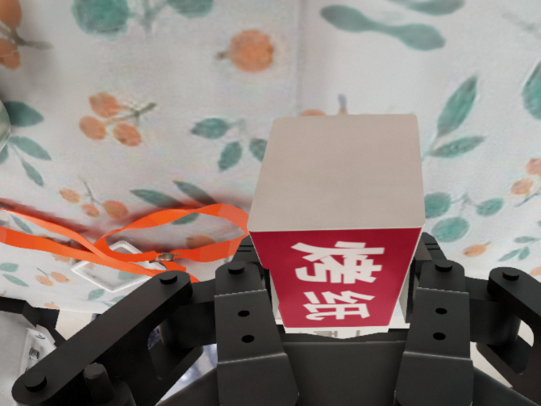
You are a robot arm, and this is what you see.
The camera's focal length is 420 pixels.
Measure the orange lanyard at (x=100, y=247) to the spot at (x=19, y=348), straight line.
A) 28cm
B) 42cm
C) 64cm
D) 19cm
A) 28cm
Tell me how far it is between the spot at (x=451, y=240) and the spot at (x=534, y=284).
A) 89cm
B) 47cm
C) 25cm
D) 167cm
C) 25cm
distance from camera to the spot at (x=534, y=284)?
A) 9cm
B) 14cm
A) 9cm
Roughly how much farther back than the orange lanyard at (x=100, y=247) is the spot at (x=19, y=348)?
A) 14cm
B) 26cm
A) 14cm
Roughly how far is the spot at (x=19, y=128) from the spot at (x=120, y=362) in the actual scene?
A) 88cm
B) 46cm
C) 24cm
C) 24cm
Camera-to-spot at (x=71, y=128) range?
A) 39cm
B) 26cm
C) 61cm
B) 26cm
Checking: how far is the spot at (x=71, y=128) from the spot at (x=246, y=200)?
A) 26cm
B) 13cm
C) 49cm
B) 13cm
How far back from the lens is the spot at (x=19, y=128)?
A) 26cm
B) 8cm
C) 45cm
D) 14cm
A) 26cm
